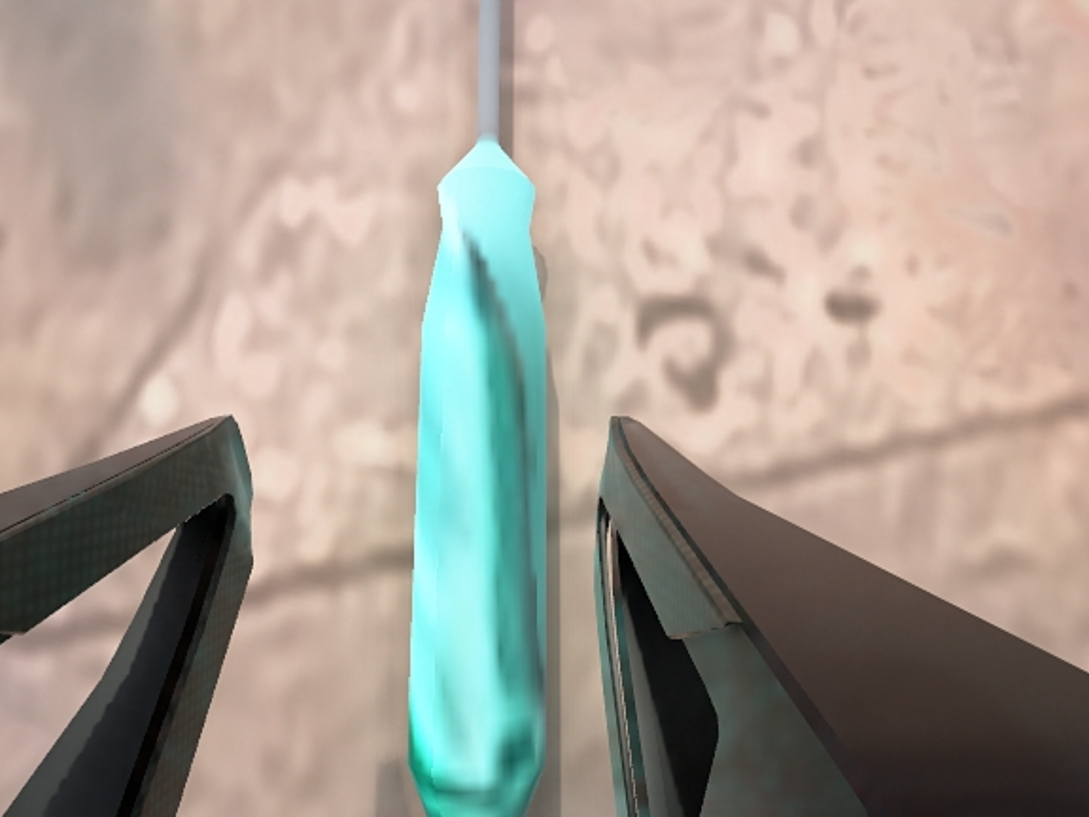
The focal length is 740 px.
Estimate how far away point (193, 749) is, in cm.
9.1
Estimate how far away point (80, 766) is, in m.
0.082
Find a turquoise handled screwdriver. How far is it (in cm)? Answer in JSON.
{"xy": [467, 683], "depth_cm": 13.8}
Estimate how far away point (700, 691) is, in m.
0.087
